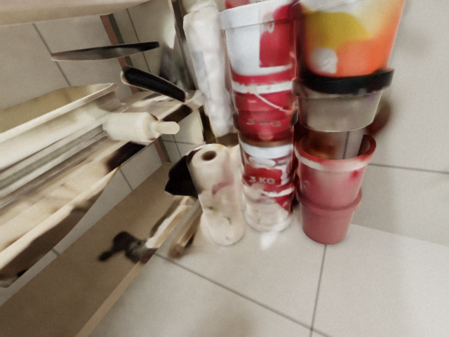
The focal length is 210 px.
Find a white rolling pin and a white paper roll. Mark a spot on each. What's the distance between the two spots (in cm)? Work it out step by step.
White rolling pin: at (139, 121), depth ≈ 41.3 cm
White paper roll: at (217, 187), depth ≈ 61.3 cm
Gap across the image ≈ 21.0 cm
Depth gap = 61.3 − 41.3 = 20.0 cm
Straight-line distance = √(gap across the image² + depth gap²) = √(21.0² + 20.0²) = 29.0 cm
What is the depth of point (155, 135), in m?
0.45
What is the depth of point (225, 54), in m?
0.58
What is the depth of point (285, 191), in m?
0.69
